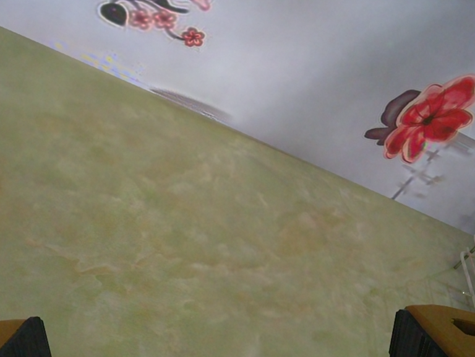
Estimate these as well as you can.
Q: Compute the lateral displacement of the surface at (128, 237) from the center of the fingertips.
A: Left: 5.8 centimeters.
Q: the surface at (97, 145) less than 64 centimeters from the end effector fingertips
Write 1 for yes and 0 for no.
A: 1
Q: The surface at (128, 237): still ahead of the fingertips after they advance 50 centimeters in the direction they face? Write 1 for yes and 0 for no.
A: 0
